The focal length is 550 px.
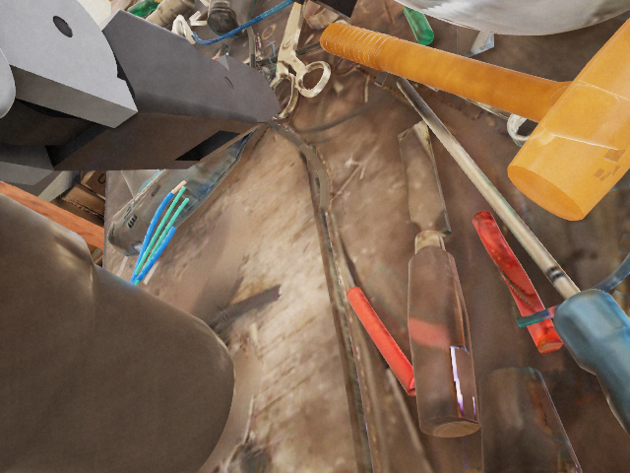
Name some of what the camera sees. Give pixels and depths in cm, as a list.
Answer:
- red sleeve [529, 296]: 27.5 cm
- long blue handled screwdriver [601, 316]: 23.3 cm
- scissors [290, 45]: 55.8 cm
- orange mallet [589, 106]: 26.1 cm

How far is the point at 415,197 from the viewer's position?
356mm

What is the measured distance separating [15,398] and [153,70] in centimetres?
18.8

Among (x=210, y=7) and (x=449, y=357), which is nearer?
(x=449, y=357)

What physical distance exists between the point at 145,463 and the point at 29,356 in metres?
0.116

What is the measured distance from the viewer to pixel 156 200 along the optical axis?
0.515 m

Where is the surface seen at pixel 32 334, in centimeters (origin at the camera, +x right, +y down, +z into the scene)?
(-13.9, 4.8, 27.2)

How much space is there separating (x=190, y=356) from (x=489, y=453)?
20.7cm

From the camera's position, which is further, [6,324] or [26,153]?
[6,324]

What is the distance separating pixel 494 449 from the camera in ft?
0.745

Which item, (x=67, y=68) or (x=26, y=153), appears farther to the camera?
(x=26, y=153)

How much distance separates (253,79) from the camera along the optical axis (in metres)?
0.266

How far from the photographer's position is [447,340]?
27.3 cm

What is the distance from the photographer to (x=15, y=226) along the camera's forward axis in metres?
0.290

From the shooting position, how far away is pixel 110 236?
0.532 m

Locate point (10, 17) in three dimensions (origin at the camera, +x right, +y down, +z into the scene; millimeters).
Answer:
(-65, -47, 119)

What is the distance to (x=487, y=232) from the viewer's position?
30.9cm

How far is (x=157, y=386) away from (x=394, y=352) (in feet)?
0.479
